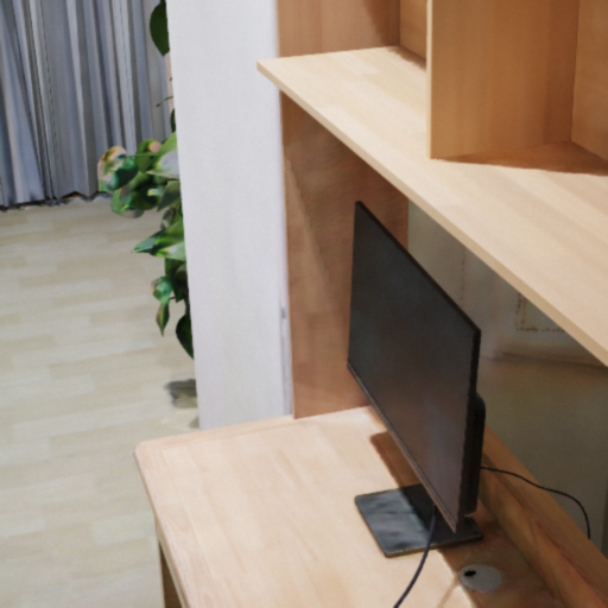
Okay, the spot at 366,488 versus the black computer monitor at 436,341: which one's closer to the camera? black computer monitor at 436,341
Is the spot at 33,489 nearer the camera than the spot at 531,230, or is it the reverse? spot at 531,230
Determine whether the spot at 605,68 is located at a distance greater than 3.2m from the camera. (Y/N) N
